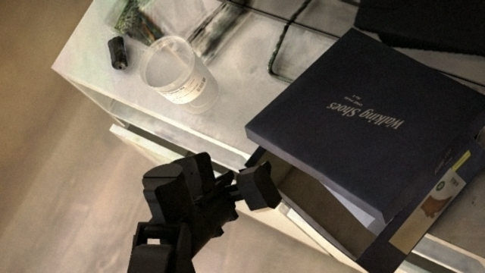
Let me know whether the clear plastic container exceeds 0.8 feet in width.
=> No
